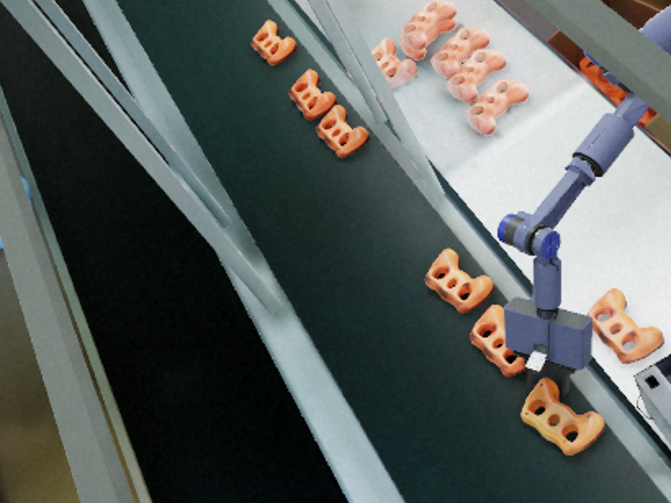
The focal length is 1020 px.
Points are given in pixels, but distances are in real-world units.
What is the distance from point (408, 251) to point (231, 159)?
611 mm

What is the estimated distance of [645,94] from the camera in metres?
0.663

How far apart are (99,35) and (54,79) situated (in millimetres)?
194

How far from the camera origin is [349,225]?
2291 millimetres

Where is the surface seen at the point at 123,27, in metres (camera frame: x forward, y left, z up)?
(3.083, 0.643, 0.681)

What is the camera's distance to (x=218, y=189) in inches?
99.00

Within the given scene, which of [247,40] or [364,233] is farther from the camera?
[247,40]

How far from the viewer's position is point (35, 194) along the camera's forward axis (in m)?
2.801

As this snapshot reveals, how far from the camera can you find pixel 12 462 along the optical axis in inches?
90.15

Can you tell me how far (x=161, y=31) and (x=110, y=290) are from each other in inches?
35.86

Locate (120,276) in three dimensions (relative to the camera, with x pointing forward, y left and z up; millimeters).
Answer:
(2493, 528, -60)

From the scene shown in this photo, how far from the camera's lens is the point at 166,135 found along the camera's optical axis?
2713 mm

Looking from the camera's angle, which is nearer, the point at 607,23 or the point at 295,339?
the point at 607,23

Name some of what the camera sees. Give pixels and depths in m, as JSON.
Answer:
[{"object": "orange controller shell", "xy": [591, 423], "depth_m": 1.769}]

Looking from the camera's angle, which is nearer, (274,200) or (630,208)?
(630,208)

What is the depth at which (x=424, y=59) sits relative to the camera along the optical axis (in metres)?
2.489

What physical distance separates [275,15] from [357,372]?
3.919 ft

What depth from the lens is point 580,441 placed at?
1772mm
